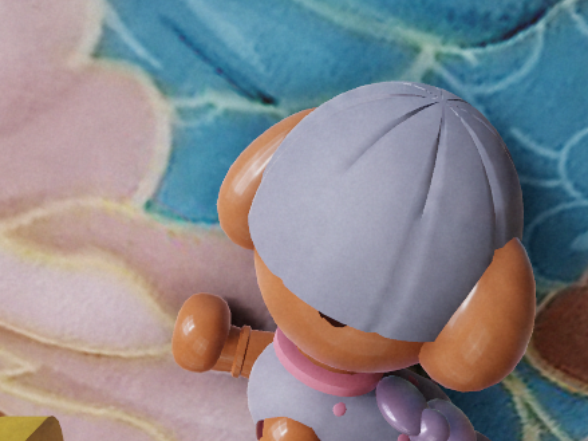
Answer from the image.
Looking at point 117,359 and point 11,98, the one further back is point 117,359.
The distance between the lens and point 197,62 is 0.13 m.
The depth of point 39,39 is 0.13 m.
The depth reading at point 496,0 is 0.13 m.
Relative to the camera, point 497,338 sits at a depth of 0.11 m.
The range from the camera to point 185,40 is 0.13 m.
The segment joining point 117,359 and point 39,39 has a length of 0.06 m.
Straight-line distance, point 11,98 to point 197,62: 0.03 m.
